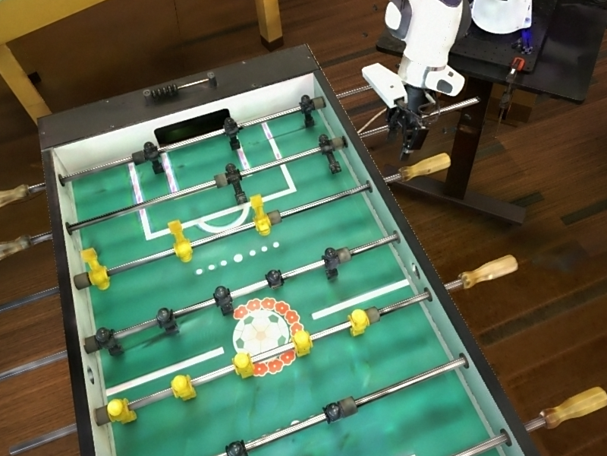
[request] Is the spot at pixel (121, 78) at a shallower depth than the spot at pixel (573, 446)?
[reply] No.
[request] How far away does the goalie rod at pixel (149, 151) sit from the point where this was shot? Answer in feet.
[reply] 4.7 ft.
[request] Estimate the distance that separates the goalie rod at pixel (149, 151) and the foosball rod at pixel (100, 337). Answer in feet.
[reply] 1.6 ft.
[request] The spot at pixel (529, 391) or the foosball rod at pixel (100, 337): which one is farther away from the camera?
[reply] The spot at pixel (529, 391).
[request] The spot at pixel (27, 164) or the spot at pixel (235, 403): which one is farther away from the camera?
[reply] The spot at pixel (27, 164).
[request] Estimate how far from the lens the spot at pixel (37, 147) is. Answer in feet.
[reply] 8.5 ft.
